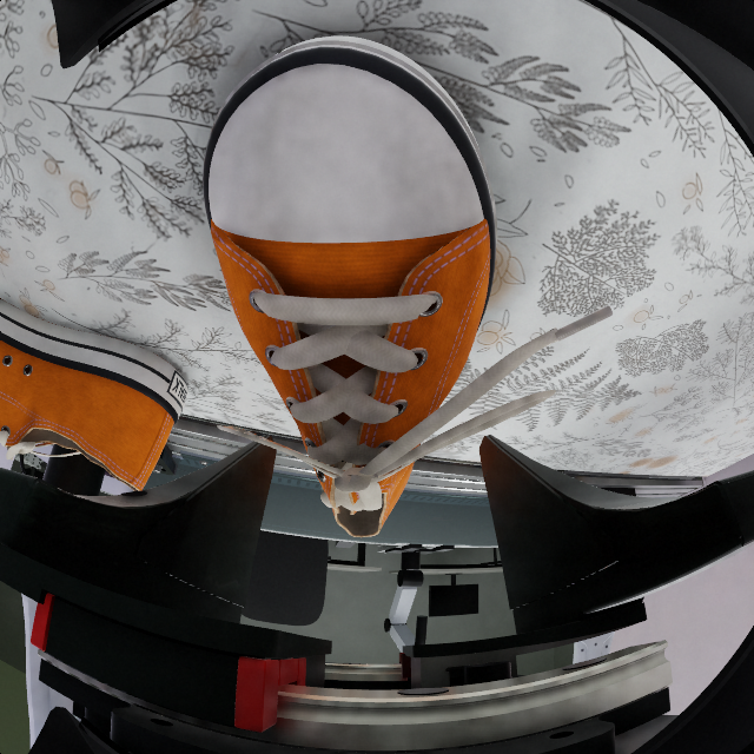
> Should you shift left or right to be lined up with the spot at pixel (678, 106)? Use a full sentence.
To reach the spot at pixel (678, 106), the hand has to go right.
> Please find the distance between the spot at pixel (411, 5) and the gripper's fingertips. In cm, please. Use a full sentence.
Distance from the claw tips to the spot at pixel (411, 5) is estimated at 14.3 cm.
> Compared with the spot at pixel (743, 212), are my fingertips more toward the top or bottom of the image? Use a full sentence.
The fingertips are closer to the bottom edge than the spot at pixel (743, 212).
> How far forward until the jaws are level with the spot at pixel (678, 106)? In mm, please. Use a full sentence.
Measured along the approach axis, the fingertips are short of the spot at pixel (678, 106) by 26 mm.
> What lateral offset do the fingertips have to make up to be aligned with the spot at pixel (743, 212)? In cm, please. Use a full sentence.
The left/right gap between the gripper fingers and the spot at pixel (743, 212) measures 15.2 cm right.
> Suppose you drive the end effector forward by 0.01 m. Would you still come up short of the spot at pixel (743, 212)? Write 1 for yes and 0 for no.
1
